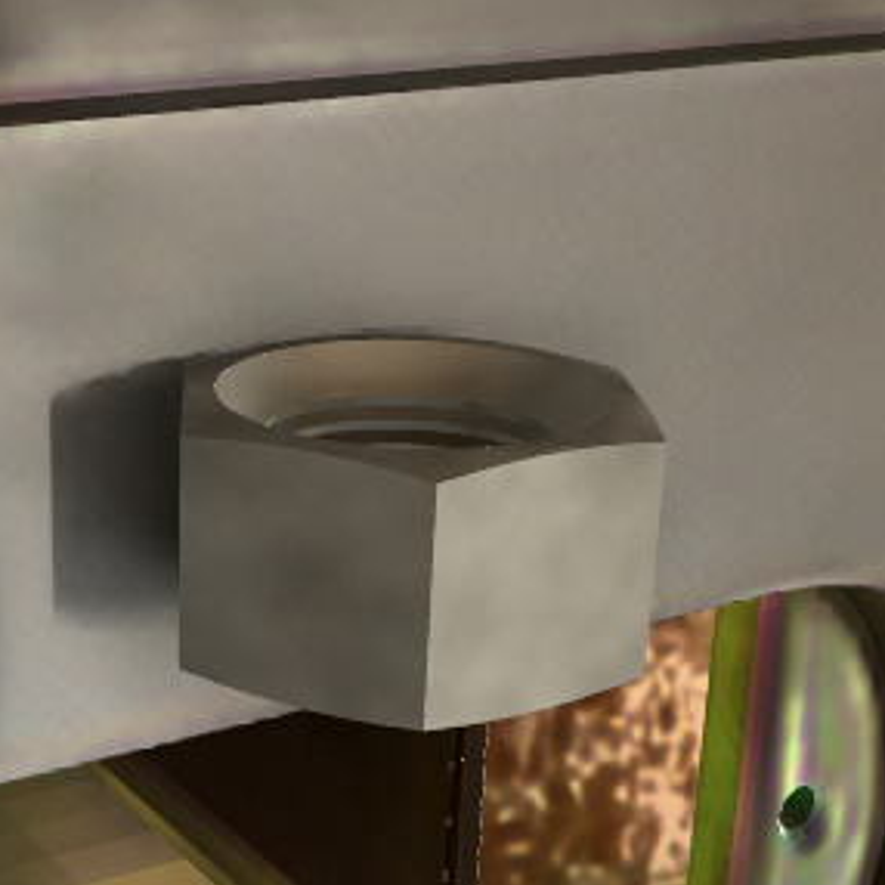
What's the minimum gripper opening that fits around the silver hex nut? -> about 0.033 m
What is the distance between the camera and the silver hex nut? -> about 0.125 m
